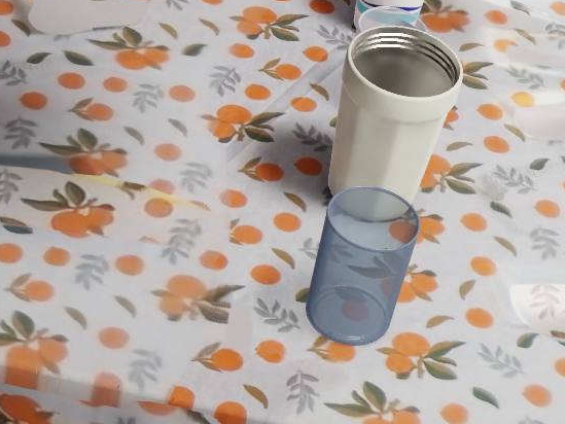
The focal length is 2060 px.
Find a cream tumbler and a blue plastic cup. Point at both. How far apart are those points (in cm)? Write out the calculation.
Cream tumbler: pixel (392, 147), depth ≈ 153.3 cm
Blue plastic cup: pixel (355, 273), depth ≈ 143.5 cm
Gap across the image ≈ 8.9 cm
Depth gap = 153.3 − 143.5 = 9.8 cm
Total distance = √(gap across the image² + depth gap²) = √(8.9² + 9.8²) = 13.2 cm
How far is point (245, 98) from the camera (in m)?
1.677
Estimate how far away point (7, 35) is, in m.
1.676
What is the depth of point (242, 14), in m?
1.763
